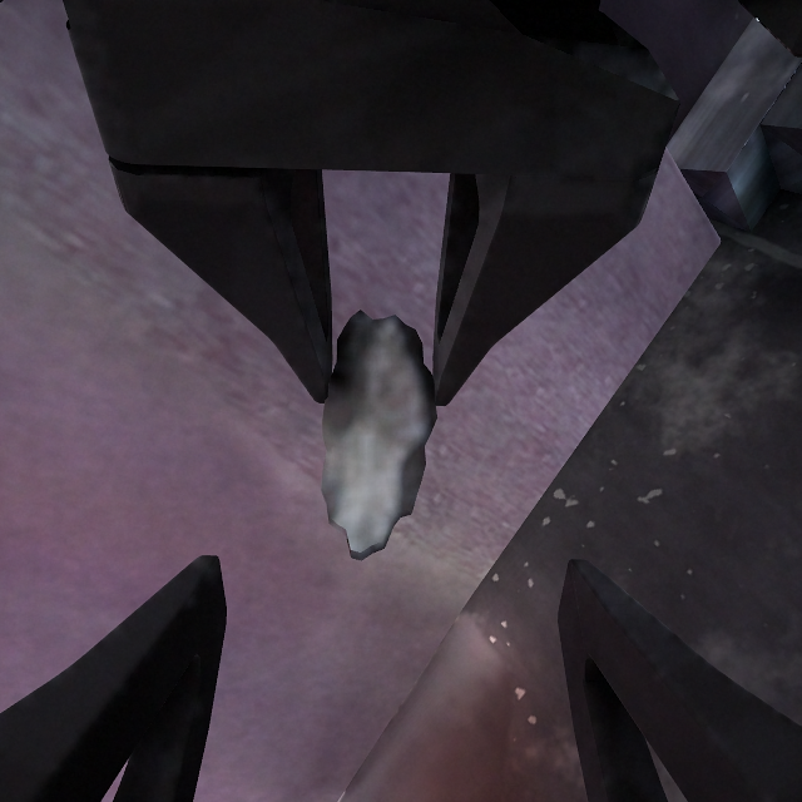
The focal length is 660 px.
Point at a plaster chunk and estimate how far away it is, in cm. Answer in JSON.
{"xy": [359, 484], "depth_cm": 14.4}
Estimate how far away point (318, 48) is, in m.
0.074
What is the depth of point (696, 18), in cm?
37.1
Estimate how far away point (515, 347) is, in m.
0.344
